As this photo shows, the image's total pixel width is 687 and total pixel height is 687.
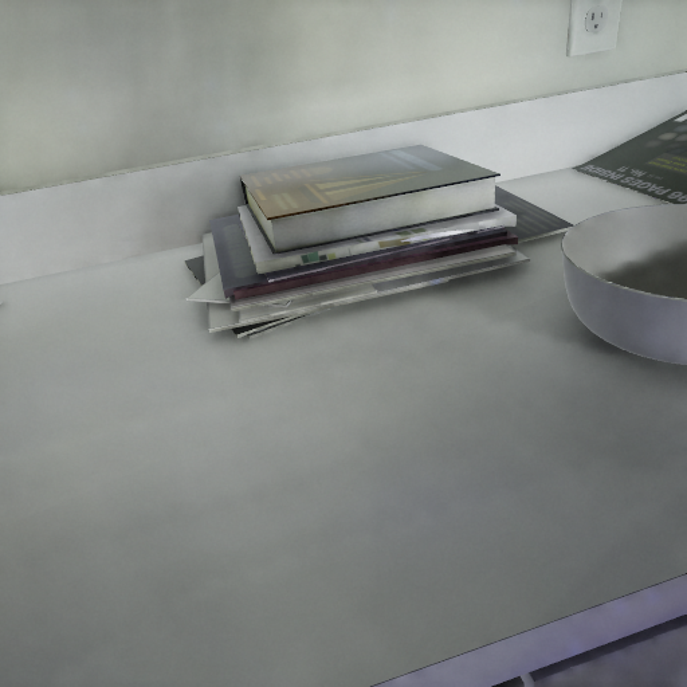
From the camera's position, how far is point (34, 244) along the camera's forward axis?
25.35 inches

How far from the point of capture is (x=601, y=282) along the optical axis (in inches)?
13.75

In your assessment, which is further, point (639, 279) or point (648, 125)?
point (648, 125)

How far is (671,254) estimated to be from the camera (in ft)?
1.49

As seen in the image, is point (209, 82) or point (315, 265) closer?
point (315, 265)

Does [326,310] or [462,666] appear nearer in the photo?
[462,666]

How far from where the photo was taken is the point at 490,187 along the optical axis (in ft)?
1.78

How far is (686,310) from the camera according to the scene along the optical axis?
1.050 feet

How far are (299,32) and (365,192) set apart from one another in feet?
0.81

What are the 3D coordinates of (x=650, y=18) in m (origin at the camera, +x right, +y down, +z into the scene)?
(0.413, -0.438, 0.727)

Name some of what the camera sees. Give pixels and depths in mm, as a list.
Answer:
- thin book (273, 260): 497 mm
- maroon magazine (256, 289): 486 mm
- thick book (421, 173): 568 mm
- blue magazine (234, 265): 531 mm

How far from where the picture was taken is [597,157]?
768 millimetres

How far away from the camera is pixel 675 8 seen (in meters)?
0.73

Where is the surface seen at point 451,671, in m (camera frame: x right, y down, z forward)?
(0.047, 0.143, 0.235)

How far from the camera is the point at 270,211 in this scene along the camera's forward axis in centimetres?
50.6

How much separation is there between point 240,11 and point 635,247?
0.48m

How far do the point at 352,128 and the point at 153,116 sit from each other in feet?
0.79

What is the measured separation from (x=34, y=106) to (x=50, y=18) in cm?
9.2
